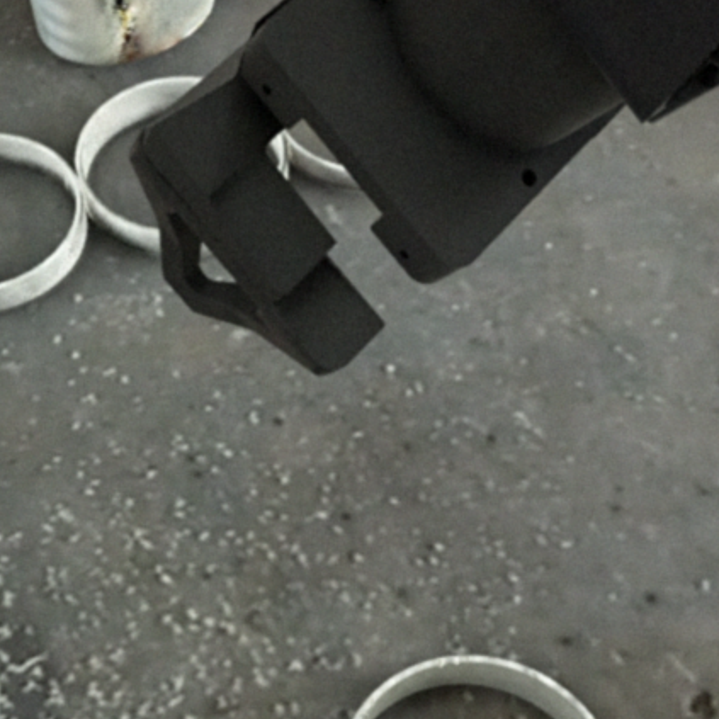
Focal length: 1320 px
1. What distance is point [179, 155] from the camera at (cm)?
Approximately 27.9 cm
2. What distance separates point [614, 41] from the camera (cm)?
Approximately 23.6 cm
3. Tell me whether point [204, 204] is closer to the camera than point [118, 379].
Yep
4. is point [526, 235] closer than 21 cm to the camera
Nope
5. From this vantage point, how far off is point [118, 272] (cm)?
Approximately 46.3 cm
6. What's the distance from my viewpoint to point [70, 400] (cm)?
Approximately 42.9 cm
